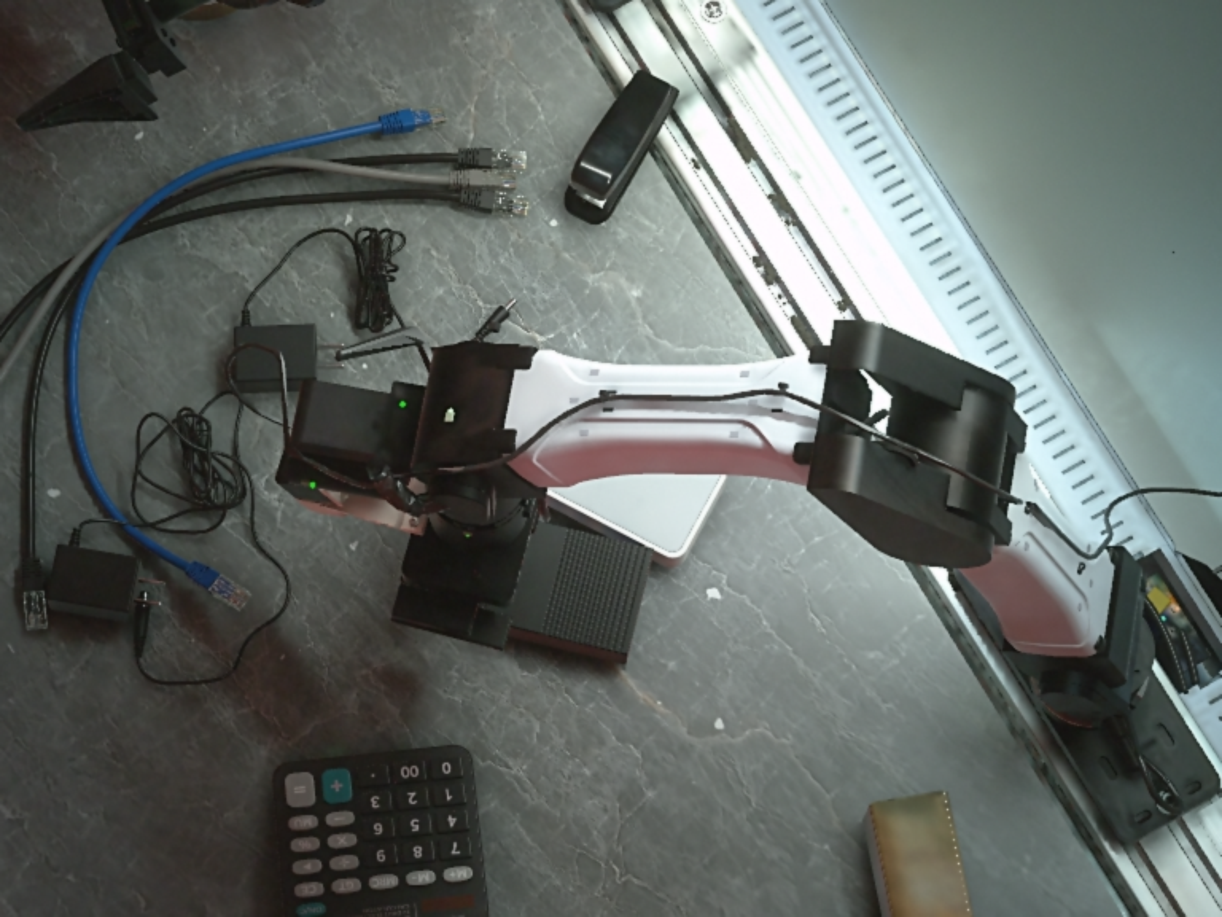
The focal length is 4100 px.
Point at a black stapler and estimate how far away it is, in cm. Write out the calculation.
Position in the image: (600, 158)
Endpoints: (577, 217), (656, 77)
Apparent size = sqrt((656 - 577)^2 + (217 - 77)^2) = 161 px
Actual size: about 10.0 cm
Depth = focal length * actual size / apparent size = 4100 * 10.0 / 161 = 254.7 cm
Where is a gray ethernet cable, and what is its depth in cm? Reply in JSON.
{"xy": [505, 180], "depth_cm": 252.0}
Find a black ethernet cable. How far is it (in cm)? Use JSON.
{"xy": [29, 593], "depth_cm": 243.3}
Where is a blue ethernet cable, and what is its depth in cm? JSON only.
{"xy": [404, 121], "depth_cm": 252.2}
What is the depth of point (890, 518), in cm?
205.4
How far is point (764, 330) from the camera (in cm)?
253.1
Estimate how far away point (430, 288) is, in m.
2.51
